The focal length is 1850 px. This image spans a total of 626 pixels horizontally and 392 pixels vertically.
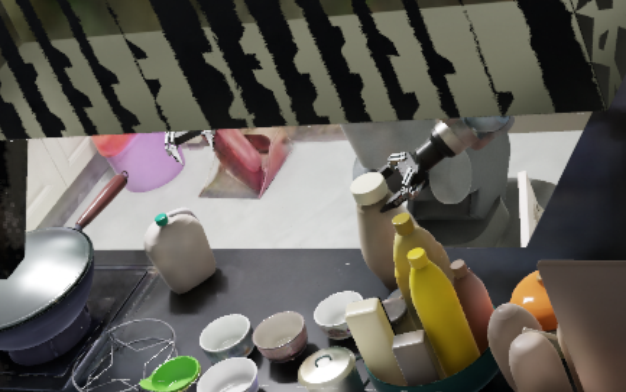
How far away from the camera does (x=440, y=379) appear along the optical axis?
11.274ft

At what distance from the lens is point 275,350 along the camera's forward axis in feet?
12.195

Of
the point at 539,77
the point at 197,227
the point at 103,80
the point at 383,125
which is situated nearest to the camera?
the point at 539,77

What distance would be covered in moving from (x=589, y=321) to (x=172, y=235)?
1.223 metres

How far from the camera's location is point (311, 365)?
3.529 m

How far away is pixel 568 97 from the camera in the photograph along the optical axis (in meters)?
2.761

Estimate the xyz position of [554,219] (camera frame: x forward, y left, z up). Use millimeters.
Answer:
(3826, -498, -48)

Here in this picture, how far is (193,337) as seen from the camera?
395.2 cm

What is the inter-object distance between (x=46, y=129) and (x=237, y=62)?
18.84 inches

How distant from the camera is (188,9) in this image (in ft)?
9.748

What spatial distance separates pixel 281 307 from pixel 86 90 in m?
0.749

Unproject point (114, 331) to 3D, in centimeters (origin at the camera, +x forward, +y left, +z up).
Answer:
(407.5, 43.6, -29.9)

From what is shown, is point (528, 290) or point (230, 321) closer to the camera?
point (528, 290)

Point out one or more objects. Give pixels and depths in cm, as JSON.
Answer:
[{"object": "beige jug", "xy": [172, 236], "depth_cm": 402.9}, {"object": "grey box", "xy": [424, 362], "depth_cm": 341.0}, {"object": "pink patterned bowl", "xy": [289, 330], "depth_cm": 381.2}, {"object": "yellow bottle", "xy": [454, 358], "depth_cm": 343.3}]

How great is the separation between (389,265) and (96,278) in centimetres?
83.9

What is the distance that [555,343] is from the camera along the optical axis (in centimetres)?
342.5

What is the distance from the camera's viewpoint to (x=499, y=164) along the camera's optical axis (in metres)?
4.715

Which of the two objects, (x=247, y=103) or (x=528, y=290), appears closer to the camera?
(x=247, y=103)
